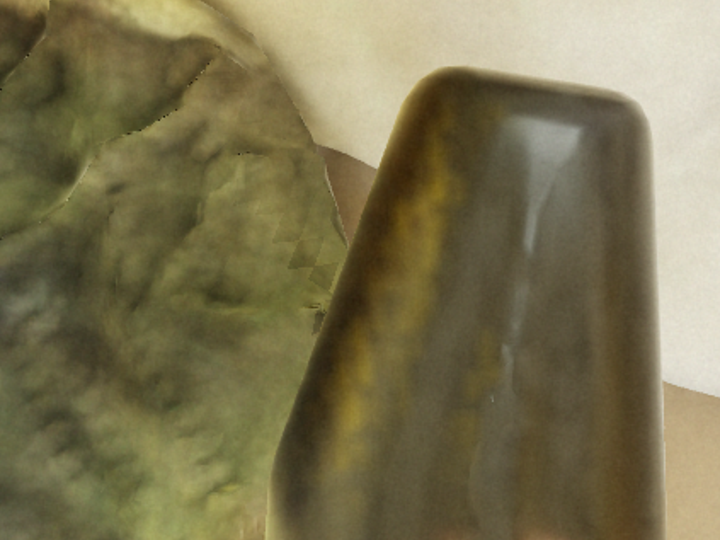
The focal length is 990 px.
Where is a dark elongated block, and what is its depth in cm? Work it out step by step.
Pixel: (463, 409)
Opposite edges: (284, 429), (663, 429)
Apparent span = 663 - 284 = 379 px
True span ≈ 4.9 cm
Depth = focal length × true span / apparent span = 990 × 4.9 / 379 = 12.8 cm
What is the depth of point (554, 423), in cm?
11.8
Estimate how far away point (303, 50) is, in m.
0.353
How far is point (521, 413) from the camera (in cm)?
11.7
